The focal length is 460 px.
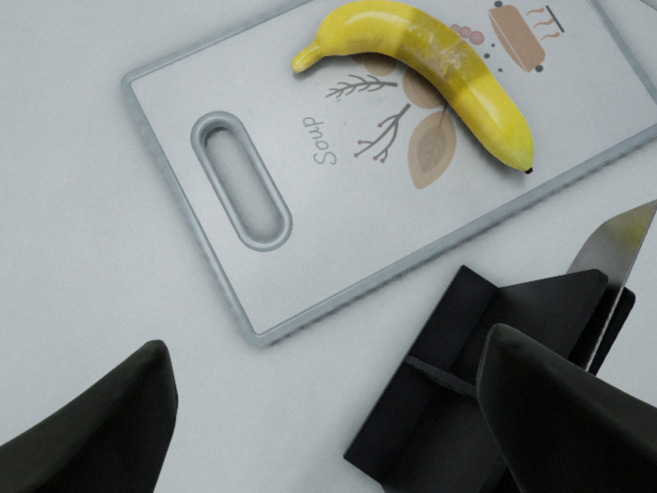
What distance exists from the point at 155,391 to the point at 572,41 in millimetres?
400

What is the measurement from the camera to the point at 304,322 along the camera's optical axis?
31.3cm

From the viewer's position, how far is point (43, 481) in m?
0.060

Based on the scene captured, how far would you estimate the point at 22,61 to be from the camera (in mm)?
345

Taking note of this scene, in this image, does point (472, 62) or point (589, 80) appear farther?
point (589, 80)

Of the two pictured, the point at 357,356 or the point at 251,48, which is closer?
the point at 357,356

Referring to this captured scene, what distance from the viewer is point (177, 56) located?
340 mm

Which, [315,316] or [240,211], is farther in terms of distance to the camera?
[240,211]

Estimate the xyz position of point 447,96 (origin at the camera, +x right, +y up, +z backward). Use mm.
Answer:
(86, 108, -332)

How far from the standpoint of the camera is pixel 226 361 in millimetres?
316

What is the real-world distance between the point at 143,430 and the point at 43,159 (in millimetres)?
313

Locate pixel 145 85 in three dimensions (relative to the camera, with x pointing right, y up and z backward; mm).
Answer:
(-134, 118, -336)

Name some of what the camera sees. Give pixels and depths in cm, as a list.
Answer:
- yellow banana [384,34]: 32.3 cm

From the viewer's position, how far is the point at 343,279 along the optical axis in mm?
320

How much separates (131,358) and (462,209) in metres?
0.278

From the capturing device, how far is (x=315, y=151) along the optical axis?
1.100ft

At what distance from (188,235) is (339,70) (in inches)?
6.58

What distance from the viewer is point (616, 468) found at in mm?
64
